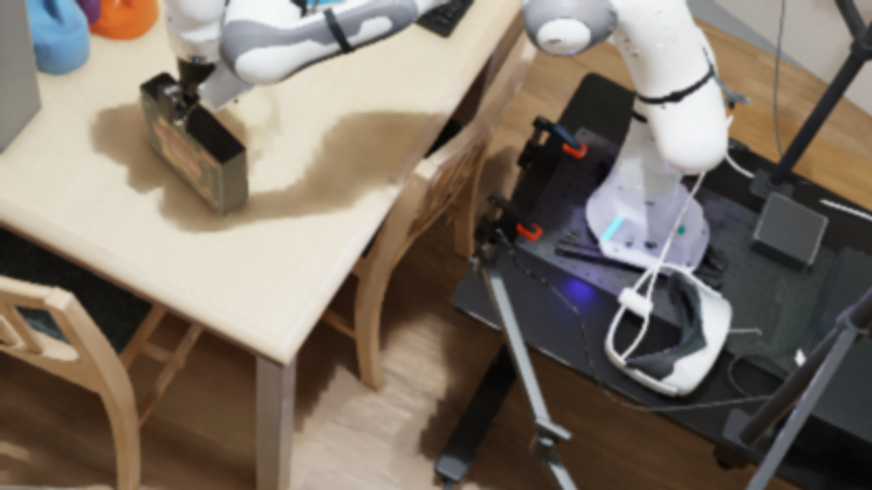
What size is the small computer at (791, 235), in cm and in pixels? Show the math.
Physical size ≈ 12.1 cm
Opposite edges: (757, 218), (817, 248)
Size in pixels = √((817 − 757)² + (248 − 218)²) = 67 px
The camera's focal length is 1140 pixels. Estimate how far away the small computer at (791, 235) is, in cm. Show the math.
Depth = focal length × physical size / size in pixels = 1140 × 12.1 / 67 = 205.9 cm
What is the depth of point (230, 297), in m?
1.795
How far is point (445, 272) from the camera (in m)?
2.803
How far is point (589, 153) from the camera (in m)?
2.114
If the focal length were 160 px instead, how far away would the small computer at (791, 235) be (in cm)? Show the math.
Depth = focal length × physical size / size in pixels = 160 × 12.1 / 67 = 28.9 cm
